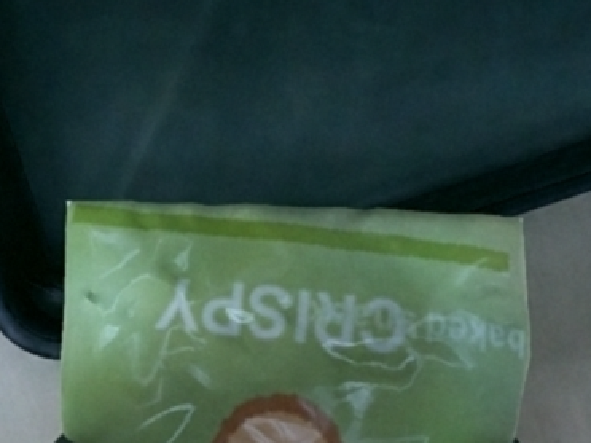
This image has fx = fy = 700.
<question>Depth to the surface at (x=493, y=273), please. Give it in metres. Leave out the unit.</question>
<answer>0.135</answer>
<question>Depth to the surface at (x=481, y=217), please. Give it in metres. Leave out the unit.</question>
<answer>0.140</answer>
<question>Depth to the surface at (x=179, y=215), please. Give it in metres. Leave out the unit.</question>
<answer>0.138</answer>
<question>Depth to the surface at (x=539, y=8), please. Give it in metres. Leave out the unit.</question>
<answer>0.193</answer>
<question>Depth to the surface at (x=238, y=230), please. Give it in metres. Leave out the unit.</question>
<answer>0.134</answer>
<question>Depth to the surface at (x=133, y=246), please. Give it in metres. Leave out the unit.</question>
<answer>0.134</answer>
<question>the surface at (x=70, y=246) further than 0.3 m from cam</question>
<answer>no</answer>
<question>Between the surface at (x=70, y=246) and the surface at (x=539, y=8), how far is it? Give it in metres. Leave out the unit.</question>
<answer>0.140</answer>
